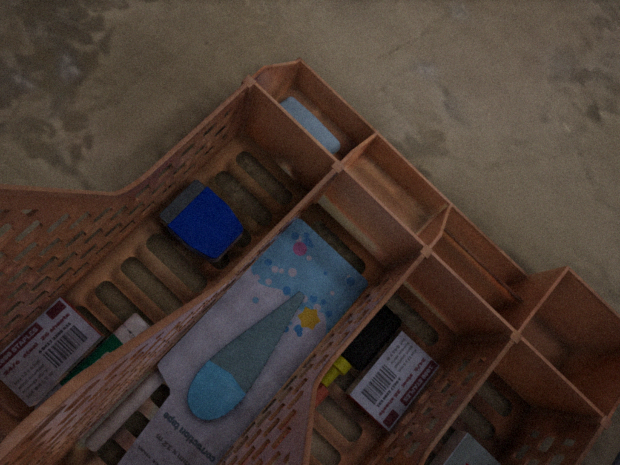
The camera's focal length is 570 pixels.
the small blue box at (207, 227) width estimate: 5.4 cm
